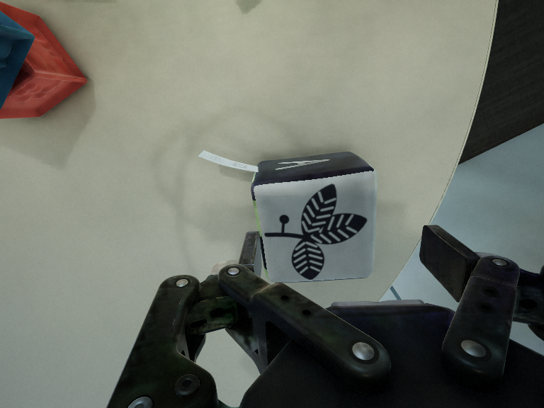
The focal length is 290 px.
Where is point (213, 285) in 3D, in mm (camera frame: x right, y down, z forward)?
(-23, 32, 113)

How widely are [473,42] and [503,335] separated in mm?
244

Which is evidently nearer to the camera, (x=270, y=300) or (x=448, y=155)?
(x=270, y=300)

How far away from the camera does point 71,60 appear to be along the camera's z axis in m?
0.226

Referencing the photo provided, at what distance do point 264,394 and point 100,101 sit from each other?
25.7 cm

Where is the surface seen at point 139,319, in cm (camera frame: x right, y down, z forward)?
(-14.3, 12.4, 31.0)

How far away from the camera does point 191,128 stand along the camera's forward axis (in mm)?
246

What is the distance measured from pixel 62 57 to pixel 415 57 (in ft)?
0.904

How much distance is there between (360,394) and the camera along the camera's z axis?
2.53 inches

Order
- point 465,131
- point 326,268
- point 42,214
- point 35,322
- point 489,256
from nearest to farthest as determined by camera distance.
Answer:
point 489,256 < point 326,268 < point 465,131 < point 42,214 < point 35,322

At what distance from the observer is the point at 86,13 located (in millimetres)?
218

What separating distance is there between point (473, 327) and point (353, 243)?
0.388 ft

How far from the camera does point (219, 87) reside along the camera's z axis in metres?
0.235

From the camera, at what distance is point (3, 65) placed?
16.9cm

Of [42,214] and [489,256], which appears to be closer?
[489,256]

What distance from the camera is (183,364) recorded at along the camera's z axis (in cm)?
7.1

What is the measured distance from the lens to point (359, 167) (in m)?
0.181

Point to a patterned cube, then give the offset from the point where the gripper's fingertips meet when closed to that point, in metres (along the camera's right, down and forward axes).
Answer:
(296, 222), offset (-0.022, -0.006, 0.019)
